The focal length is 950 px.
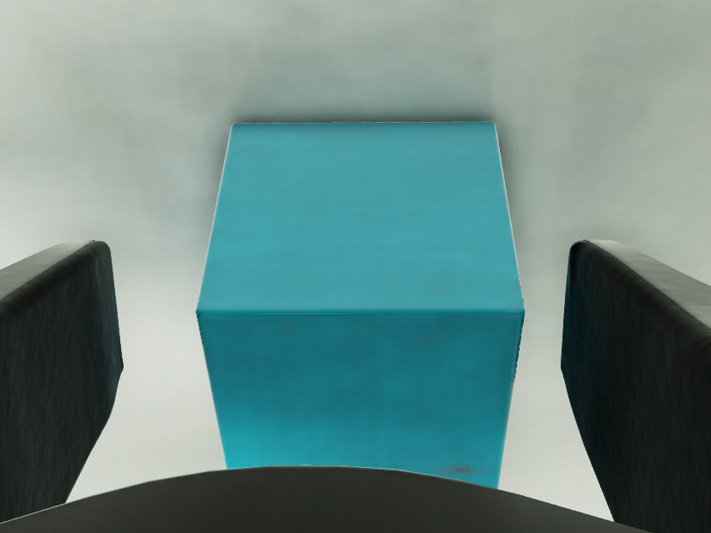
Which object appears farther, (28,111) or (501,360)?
(28,111)

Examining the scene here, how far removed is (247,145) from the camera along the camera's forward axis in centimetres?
13.7

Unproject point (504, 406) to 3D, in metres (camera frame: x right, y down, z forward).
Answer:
(0.020, 0.018, 0.124)

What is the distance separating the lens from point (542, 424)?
0.19 metres

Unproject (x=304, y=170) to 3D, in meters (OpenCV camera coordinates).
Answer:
(-0.007, -0.013, 0.132)

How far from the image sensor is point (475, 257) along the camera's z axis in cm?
11.9

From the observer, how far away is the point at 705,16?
12.8 cm

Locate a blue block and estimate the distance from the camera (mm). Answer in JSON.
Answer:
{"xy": [410, 269], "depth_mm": 117}

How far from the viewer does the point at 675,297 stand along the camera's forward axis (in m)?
0.10

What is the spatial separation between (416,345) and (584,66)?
0.05 metres

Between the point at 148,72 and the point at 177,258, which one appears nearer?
the point at 148,72

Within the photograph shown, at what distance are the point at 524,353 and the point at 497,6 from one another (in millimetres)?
72

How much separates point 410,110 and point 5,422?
7.2cm

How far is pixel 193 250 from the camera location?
0.16 meters

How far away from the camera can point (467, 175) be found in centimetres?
13.0

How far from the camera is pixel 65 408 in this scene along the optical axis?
0.384 feet

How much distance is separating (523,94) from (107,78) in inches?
2.37
